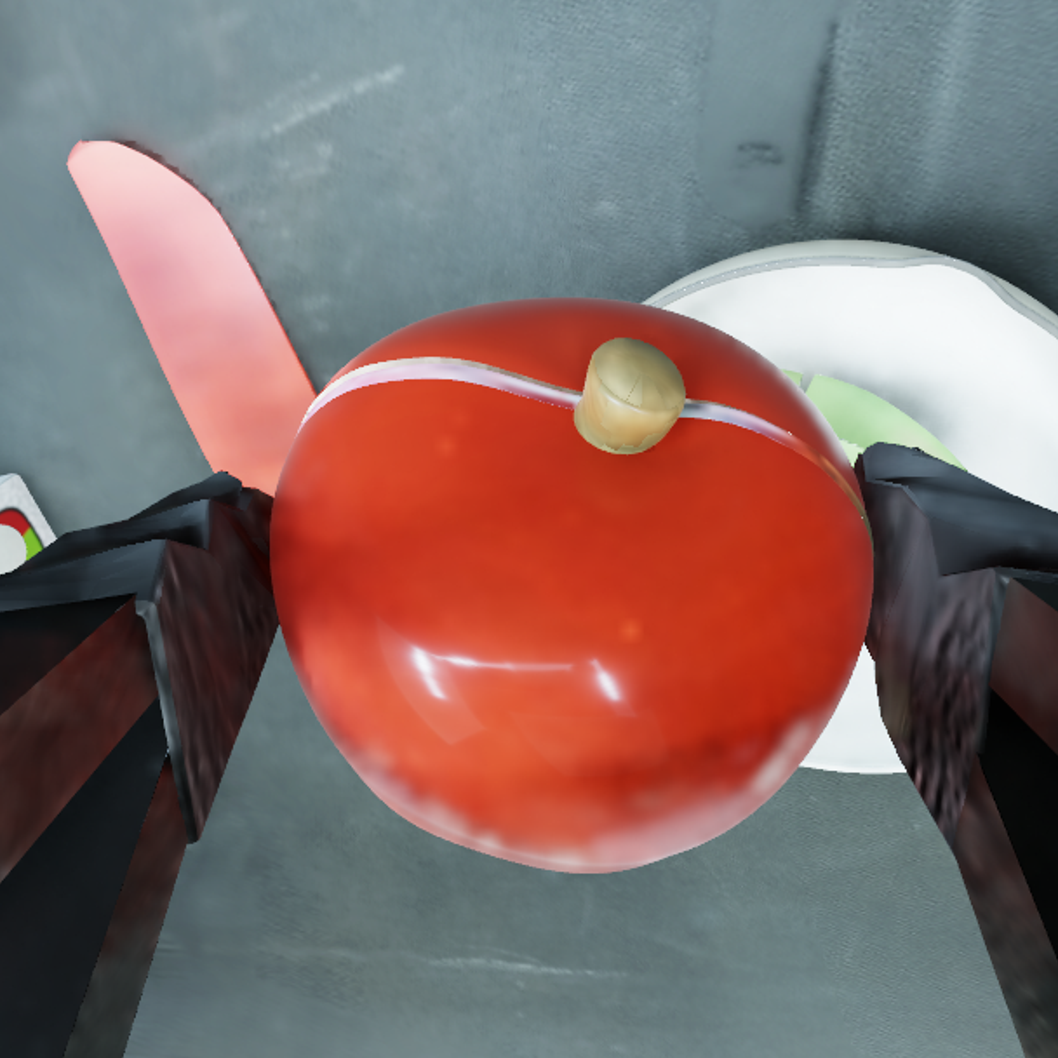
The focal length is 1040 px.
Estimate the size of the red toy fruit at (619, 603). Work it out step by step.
True size ≈ 4.7 cm
Opposite edges: (287, 647), (873, 571)
Size in the image = √((873 − 287)² + (647 − 571)²) = 591 px
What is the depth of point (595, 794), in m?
0.075
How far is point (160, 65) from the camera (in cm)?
24.5
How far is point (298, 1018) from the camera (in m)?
0.412
